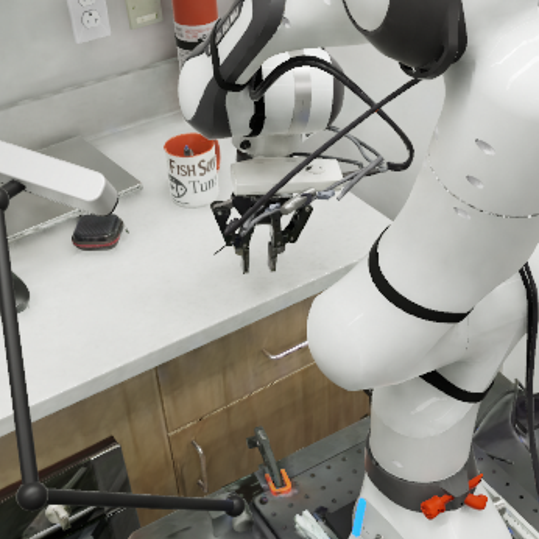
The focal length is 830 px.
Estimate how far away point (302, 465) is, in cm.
113.7
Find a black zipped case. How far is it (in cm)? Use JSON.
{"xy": [111, 231], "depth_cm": 129.2}
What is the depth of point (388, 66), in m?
1.316
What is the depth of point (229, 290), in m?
1.221
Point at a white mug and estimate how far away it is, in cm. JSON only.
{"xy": [203, 169], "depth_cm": 135.2}
